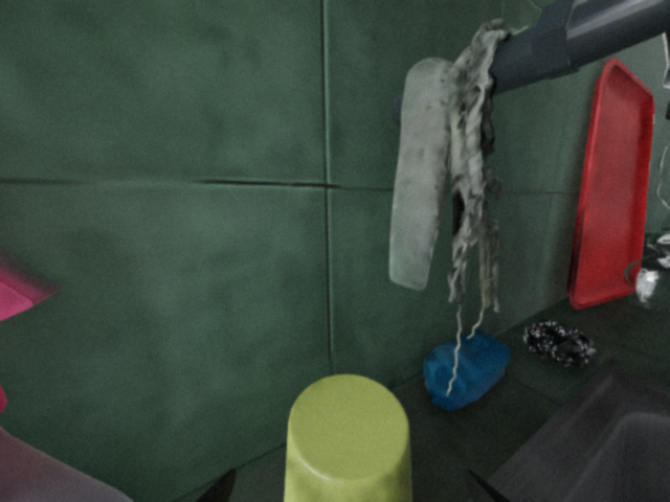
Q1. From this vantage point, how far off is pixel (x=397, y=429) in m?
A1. about 0.123 metres

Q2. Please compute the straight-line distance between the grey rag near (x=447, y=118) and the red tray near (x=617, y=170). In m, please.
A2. about 0.583 metres

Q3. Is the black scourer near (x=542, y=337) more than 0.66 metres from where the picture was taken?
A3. no

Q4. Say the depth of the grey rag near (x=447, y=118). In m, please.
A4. about 0.145 metres

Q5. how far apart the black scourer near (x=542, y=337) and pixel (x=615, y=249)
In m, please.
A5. about 0.384 metres

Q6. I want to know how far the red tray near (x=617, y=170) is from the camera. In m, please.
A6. about 0.463 metres

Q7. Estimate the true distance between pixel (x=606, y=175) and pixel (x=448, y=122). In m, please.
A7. about 0.531 metres

